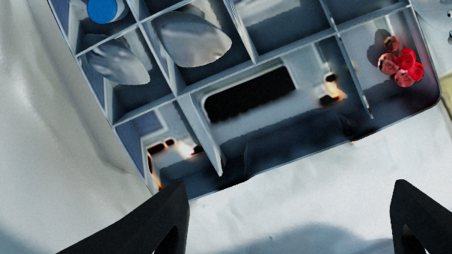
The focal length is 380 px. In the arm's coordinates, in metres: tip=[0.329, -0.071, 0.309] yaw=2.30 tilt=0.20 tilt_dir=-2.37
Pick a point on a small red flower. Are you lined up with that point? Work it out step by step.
Small red flower: at (406, 62)
Going straight down, the gripper lands at: (290, 58)
Offset right in the picture ≈ 0.103 m
Offset up in the picture ≈ -0.001 m
Picture right, in the arm's axes = (cos(yaw), sin(yaw)) = (cos(2.30), sin(2.30)) = (-0.666, 0.746)
Picture up, in the arm's axes = (-sin(yaw), cos(yaw)) = (-0.746, -0.666)
Move = offset right × picture right + offset up × picture up = 0.103 × (-0.666, 0.746) + (-0.001) × (-0.746, -0.666) = (-0.068, 0.078) m
Goal = tip + move = (0.329, -0.071) + (-0.068, 0.078) = (0.261, 0.007) m
Length of the move = √((-0.068)² + 0.078²) = 0.103 m
Lined up (within 0.02 m)? 0.103 ≥ 0.02, so no
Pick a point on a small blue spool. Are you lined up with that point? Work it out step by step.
Small blue spool: at (98, 7)
Going straight down, the gripper lands at: (290, 58)
Offset right in the picture ≈ -0.160 m
Offset up in the picture ≈ 0.056 m
Picture right, in the arm's axes = (cos(yaw), sin(yaw)) = (cos(2.30), sin(2.30)) = (-0.666, 0.746)
Picture up, in the arm's axes = (-sin(yaw), cos(yaw)) = (-0.746, -0.666)
Move = offset right × picture right + offset up × picture up = -0.160 × (-0.666, 0.746) + 0.056 × (-0.746, -0.666) = (0.065, -0.157) m
Goal = tip + move = (0.329, -0.071) + (0.065, -0.157) = (0.394, -0.228) m
Length of the move = √(0.065² + (-0.157)²) = 0.170 m
Lined up (within 0.02 m)? 0.170 ≥ 0.02, so no
